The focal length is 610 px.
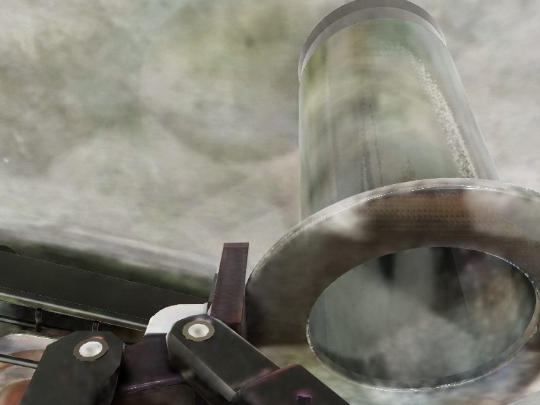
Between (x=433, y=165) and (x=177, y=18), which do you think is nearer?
(x=433, y=165)

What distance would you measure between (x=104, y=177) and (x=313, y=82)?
0.467 feet

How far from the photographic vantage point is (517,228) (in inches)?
4.66

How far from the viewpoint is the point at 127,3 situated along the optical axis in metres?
0.243

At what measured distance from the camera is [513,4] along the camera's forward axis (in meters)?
0.240

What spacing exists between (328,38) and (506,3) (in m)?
0.083

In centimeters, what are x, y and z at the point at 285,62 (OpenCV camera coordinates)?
(0.6, -5.9, 25.8)

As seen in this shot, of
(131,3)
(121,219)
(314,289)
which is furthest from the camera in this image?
(121,219)

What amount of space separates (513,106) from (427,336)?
0.463 feet

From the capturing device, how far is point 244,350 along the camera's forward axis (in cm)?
10.6

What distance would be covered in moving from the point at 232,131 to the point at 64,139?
0.079 meters

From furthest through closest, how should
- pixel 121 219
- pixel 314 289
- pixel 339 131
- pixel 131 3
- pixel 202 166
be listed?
pixel 121 219
pixel 202 166
pixel 131 3
pixel 339 131
pixel 314 289

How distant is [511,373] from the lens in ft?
0.490

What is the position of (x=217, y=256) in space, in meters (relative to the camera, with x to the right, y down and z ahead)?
(-0.028, 0.029, 0.331)

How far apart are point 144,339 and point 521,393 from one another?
0.097 m

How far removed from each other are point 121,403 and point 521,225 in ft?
0.265

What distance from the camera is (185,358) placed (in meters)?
0.105

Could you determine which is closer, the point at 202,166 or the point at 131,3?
the point at 131,3

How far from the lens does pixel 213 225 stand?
31.7 cm

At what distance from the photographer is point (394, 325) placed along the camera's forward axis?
0.174 m

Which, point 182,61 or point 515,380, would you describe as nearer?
point 515,380

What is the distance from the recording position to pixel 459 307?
0.170 m

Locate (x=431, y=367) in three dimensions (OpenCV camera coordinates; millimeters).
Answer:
(42, 43, 162)
